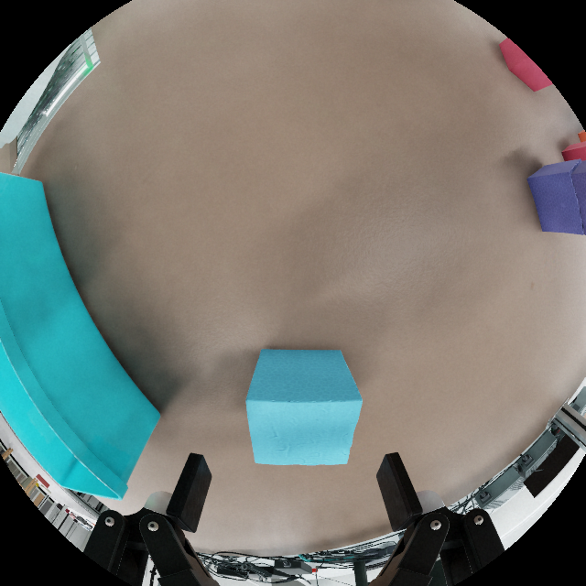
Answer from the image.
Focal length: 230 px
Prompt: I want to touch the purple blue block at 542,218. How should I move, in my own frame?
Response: Right by 0.262 m, up by 0.151 m and forward by 0.067 m.

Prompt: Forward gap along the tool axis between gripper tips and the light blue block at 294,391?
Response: About 0.024 m.

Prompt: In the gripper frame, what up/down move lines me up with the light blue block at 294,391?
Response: Up by 0.025 m.

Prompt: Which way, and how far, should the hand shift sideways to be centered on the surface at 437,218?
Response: Right by 0.106 m.

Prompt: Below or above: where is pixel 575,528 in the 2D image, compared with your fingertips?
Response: Below.

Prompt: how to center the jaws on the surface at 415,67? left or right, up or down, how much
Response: Right by 0.106 m and up by 0.270 m.

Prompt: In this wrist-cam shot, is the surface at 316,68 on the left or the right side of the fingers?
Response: Right.

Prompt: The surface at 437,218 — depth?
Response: About 0.142 m.

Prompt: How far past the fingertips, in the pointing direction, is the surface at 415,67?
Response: About 0.074 m.

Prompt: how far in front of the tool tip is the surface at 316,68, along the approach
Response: About 0.075 m.

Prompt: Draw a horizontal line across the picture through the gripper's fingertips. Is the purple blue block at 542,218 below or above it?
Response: Above.

